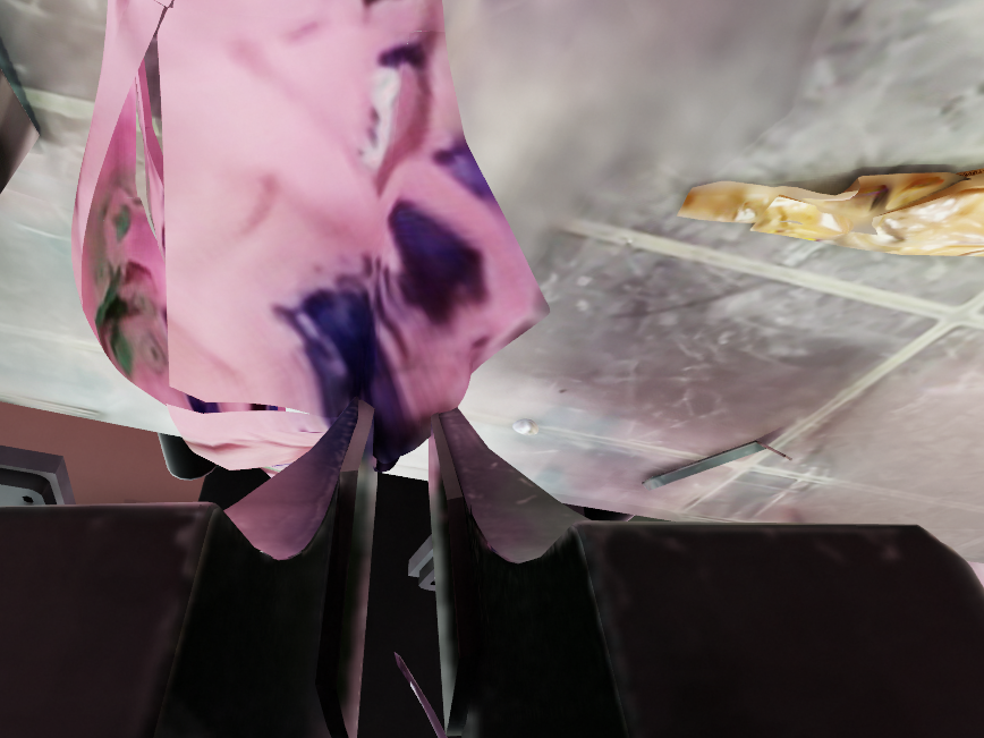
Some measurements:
do i go right to grab the metal bracket strip? (Y/N)
Answer:
Y
how much further forward from the fingertips to the metal bracket strip
Report lengths in cm.
Answer:
Around 9.6 cm forward.
Sideways move to line up with the crumpled golden-brown wad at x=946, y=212, please. Report lengths in cm.
Answer:
From here, 18.4 cm to the right.
In the direction the gripper is pointing, how far off is the crumpled golden-brown wad (cm)?
Answer:
8.6 cm or so.
